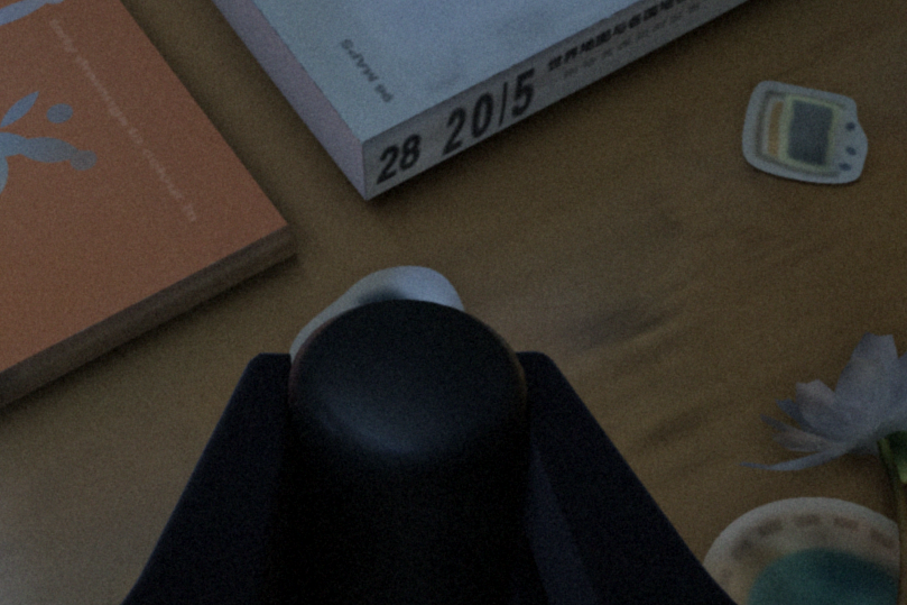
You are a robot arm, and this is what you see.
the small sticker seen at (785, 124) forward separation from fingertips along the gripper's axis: 25 centimetres
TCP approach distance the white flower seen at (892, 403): 14 centimetres
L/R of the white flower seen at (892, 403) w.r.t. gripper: right
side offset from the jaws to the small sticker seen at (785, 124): 13 centimetres to the right
